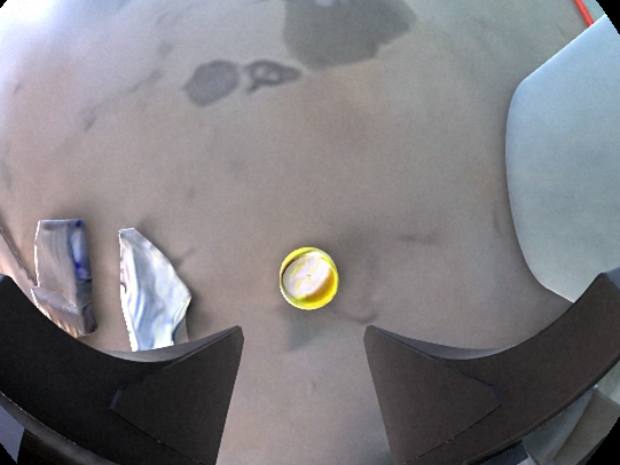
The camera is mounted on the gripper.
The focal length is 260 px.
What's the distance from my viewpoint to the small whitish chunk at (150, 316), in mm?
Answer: About 165 millimeters
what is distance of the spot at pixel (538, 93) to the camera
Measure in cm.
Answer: About 11.9 centimeters
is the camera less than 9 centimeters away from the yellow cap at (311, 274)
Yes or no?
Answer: No
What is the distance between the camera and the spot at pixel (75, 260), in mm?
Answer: About 152 millimeters
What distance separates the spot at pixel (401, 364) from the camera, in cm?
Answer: About 7.5 centimeters
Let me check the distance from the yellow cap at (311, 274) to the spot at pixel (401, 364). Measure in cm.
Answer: About 10.2 centimeters
